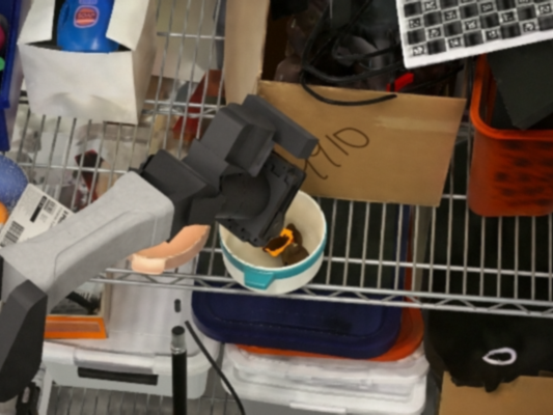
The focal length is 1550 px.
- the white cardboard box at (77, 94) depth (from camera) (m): 1.92
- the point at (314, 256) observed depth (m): 1.77
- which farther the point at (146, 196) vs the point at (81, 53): point at (81, 53)
